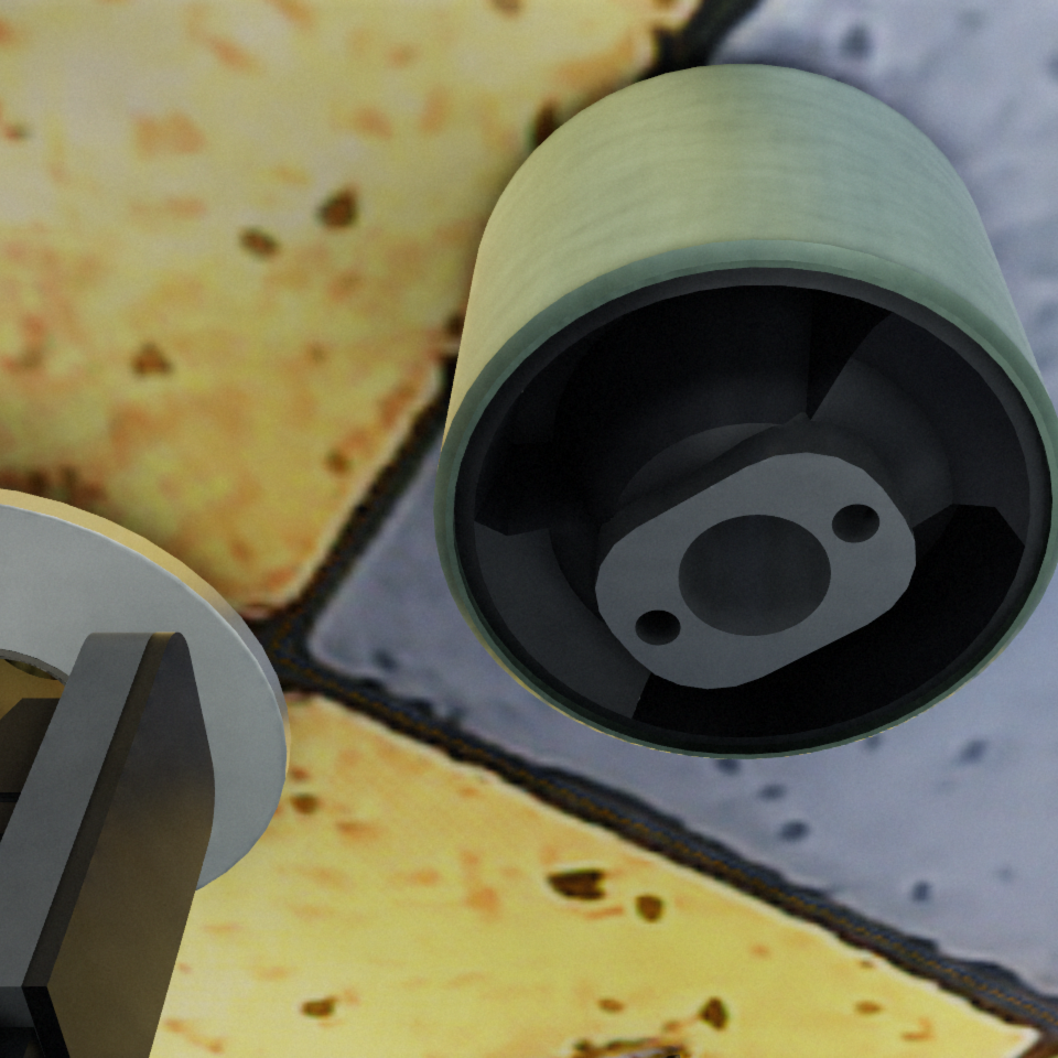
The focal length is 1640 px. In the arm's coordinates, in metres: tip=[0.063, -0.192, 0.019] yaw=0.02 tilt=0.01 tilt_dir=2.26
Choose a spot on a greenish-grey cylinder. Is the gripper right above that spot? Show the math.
Greenish-grey cylinder: at (719, 304)
Spot straight below the gripper: (686, 279)
Gap right in the image ~ 0.002 m
Gap up in the image ~ 0.018 m
Image right, in the arm's axes = (cos(yaw), sin(yaw)) = (cos(0.02), sin(0.02)) = (1.000, 0.020)
Image up, in the arm's axes = (-sin(yaw), cos(yaw)) = (-0.020, 1.000)
Move = gap right * image right + gap up * image up = 0.002 * (1.000, 0.020) + 0.018 * (-0.020, 1.000) = (0.002, 0.018) m
New position = tip + move = (0.063, -0.192) + (0.002, 0.018) = (0.065, -0.174) m
Length of the move = sqrt(0.002**2 + 0.018**2) = 0.018 m
Lined up (within 0.02 m)? 0.018 < 0.02, so yes
